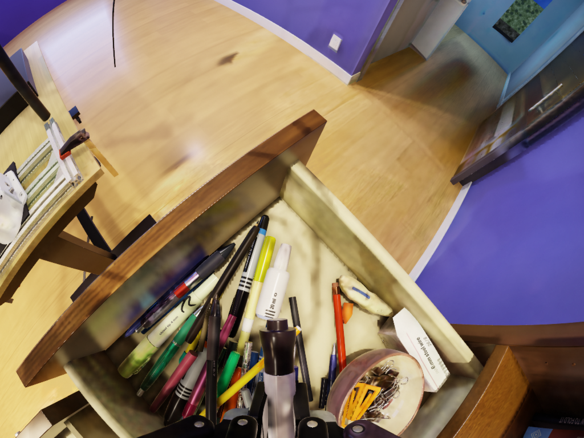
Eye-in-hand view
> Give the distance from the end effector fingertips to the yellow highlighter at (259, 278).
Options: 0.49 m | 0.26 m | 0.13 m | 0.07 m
0.13 m
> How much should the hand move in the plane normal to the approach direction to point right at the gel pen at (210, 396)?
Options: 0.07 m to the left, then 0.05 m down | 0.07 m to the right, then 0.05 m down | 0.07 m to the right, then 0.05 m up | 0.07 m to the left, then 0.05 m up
0.07 m to the left, then 0.05 m down
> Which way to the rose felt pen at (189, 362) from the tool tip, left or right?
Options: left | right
left
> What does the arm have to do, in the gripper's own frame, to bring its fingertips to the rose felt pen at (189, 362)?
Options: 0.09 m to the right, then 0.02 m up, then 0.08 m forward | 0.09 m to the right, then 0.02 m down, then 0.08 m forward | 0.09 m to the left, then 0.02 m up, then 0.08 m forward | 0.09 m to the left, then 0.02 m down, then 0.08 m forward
0.09 m to the left, then 0.02 m down, then 0.08 m forward
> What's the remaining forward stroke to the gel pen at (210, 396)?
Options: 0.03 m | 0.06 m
0.06 m
